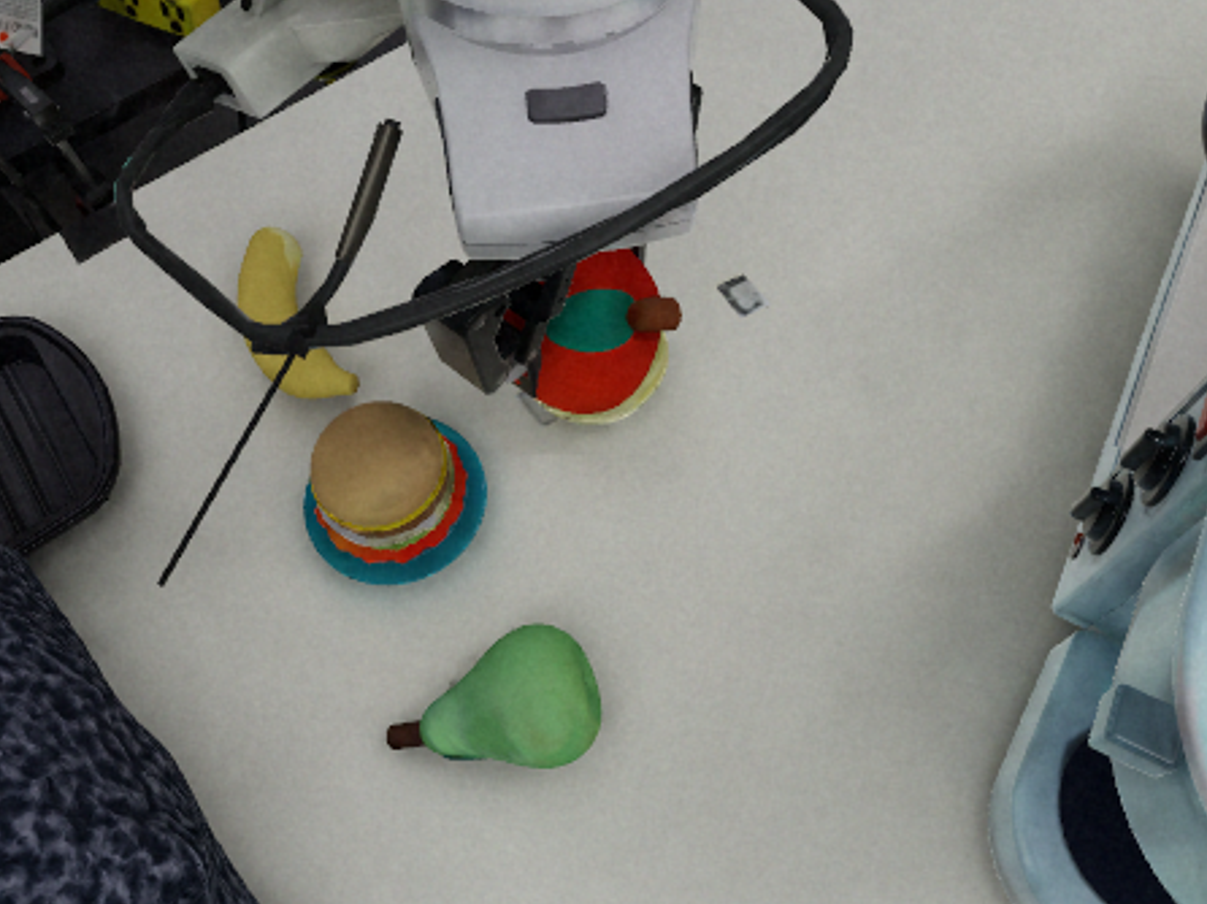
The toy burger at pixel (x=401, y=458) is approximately 82 mm in width.
